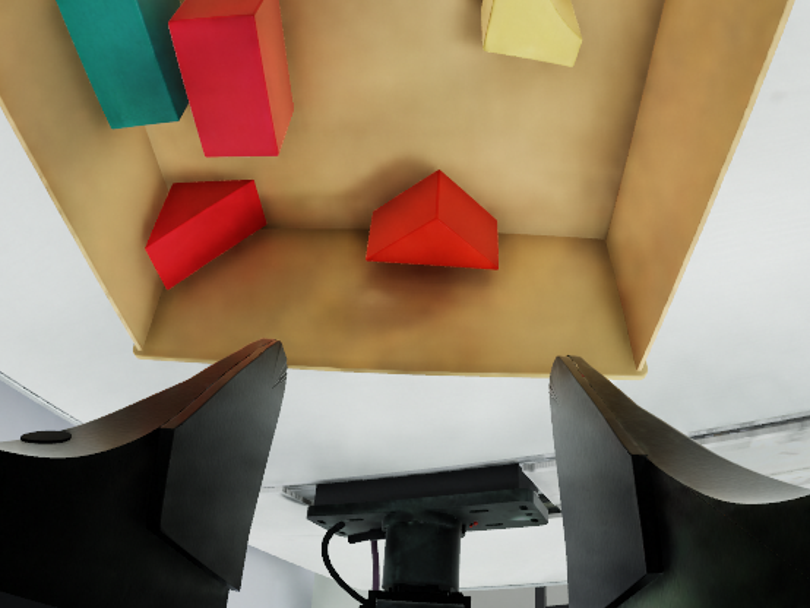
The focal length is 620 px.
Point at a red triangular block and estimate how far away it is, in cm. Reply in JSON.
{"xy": [449, 222], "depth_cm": 20.7}
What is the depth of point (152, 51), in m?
0.146
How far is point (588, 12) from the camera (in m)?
0.159
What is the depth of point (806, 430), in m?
0.379
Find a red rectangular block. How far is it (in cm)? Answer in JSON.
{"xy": [228, 37], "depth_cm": 14.3}
